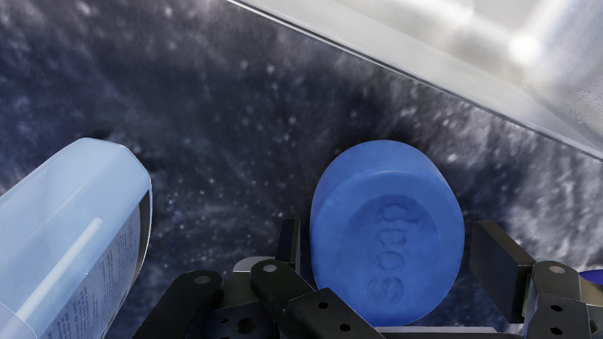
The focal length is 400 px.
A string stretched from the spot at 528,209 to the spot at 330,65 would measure 10 cm.
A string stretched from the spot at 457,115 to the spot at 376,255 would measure 6 cm.
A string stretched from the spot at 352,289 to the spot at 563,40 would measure 23 cm.
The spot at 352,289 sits 15 cm from the camera.
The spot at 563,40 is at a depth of 26 cm.
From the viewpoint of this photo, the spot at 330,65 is 14 cm away.
